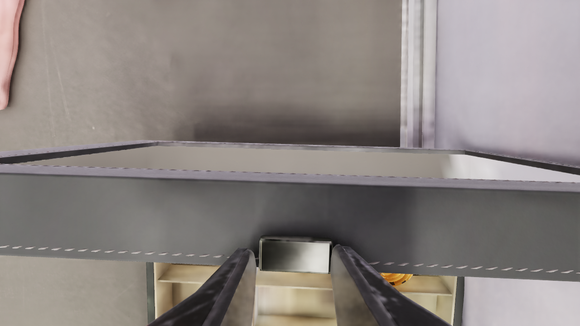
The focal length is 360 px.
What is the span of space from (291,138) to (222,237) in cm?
29.9

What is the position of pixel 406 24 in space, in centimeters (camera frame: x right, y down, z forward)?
(12.8, -15.3, 39.7)

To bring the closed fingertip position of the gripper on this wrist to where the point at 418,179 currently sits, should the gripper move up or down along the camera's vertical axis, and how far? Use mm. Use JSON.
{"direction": "up", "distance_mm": 18}

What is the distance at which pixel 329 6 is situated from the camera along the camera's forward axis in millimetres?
391

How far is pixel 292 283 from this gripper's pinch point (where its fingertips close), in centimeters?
30.5

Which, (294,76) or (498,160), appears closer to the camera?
(498,160)

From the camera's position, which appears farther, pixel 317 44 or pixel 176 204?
pixel 317 44

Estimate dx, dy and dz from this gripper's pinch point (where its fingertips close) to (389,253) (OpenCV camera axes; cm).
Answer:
(3.1, 0.6, 0.8)

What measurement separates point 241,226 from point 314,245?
0.025 metres

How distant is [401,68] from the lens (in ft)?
1.325

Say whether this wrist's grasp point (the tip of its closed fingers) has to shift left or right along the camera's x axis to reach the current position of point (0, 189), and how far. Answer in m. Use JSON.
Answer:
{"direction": "left", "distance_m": 0.101}

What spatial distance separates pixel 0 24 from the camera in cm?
39.8

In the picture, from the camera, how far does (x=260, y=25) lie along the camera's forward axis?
0.398 m

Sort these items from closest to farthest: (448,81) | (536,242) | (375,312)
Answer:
(375,312), (536,242), (448,81)

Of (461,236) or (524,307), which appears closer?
(461,236)

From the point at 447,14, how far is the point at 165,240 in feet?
1.284

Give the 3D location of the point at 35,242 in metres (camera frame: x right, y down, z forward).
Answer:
(-0.088, 0.027, 0.124)

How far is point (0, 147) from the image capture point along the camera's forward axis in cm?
43.5

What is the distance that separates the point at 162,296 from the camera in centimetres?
41.3

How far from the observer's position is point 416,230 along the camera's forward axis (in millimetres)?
117

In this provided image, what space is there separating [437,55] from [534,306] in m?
0.287

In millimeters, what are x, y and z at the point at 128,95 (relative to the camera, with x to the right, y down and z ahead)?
(-187, -78, 417)

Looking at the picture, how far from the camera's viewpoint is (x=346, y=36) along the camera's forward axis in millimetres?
395

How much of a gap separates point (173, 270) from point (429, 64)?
1.267ft

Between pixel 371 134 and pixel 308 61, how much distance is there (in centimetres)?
10.8

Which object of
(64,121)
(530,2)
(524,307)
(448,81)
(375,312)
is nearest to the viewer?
(375,312)

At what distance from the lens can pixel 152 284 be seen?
0.393 metres
